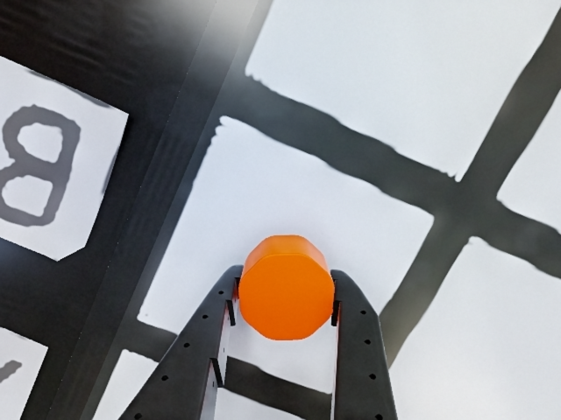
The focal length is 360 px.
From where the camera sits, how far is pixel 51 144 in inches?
4.84

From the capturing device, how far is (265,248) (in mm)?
117

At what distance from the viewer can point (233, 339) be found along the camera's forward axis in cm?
14.0

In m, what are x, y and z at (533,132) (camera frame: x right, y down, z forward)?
(0.087, -0.027, 0.122)

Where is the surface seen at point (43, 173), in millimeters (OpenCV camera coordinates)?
(-83, -13, 125)

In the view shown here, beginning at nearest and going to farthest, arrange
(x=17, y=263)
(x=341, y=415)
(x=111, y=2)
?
(x=341, y=415) < (x=111, y=2) < (x=17, y=263)

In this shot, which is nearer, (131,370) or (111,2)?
(111,2)

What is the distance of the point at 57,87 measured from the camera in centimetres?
11.9

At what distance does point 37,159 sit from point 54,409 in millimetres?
104

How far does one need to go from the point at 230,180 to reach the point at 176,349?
2.26 inches

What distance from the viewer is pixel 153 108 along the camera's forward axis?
4.74 inches

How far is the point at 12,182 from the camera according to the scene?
0.13 m

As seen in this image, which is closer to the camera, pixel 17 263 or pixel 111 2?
pixel 111 2

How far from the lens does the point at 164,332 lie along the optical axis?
0.457ft

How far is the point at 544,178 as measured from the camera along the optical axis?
0.12 m

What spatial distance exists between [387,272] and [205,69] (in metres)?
0.10

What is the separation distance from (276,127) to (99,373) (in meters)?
0.12

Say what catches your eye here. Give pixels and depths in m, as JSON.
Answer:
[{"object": "round orange token", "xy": [273, 293], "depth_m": 0.112}]
